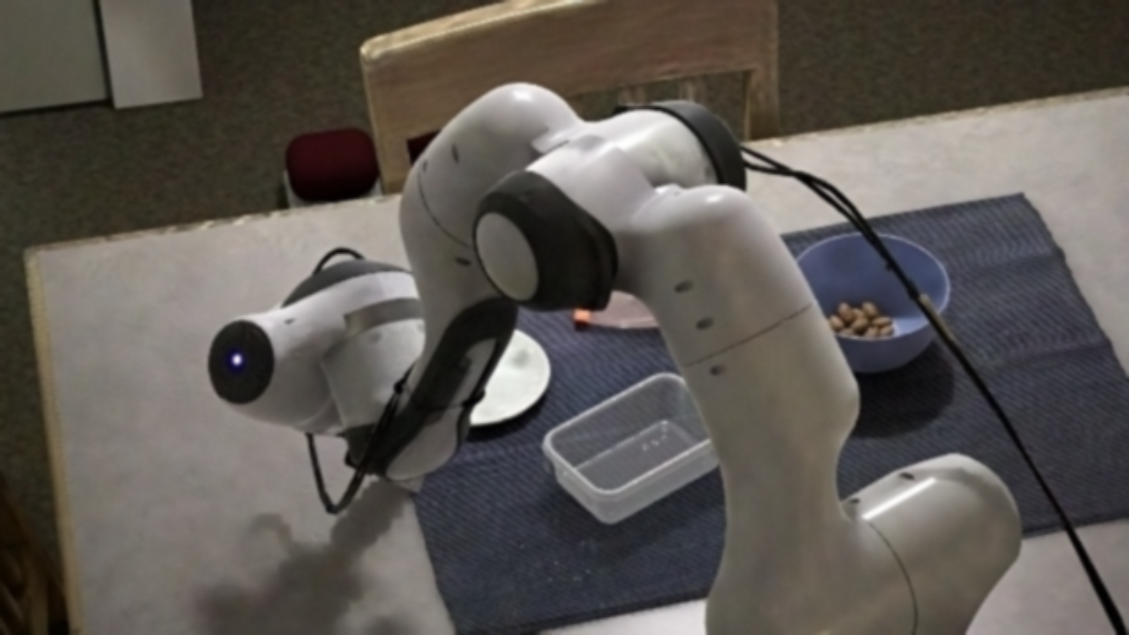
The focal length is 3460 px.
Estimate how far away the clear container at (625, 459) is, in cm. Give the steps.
Physical span ≈ 10.3 cm
Edges: (605, 401), (657, 499)
Span in pixels = √((657 - 605)² + (499 - 401)²) = 111 px
Distance from the camera = focal length · physical span / span in pixels = 3460 · 10.3 / 111 = 321.1 cm
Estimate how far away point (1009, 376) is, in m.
3.180
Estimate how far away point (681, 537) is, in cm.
303.4
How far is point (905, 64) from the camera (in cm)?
478.3
